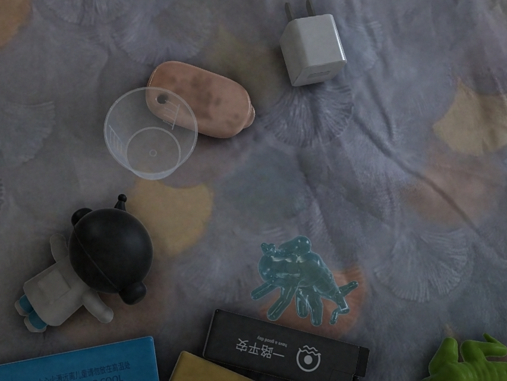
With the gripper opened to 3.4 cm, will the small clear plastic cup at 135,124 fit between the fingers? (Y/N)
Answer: N
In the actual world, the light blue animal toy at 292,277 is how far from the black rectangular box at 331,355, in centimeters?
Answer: 4.4 cm
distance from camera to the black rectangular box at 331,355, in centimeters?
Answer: 25.0 cm
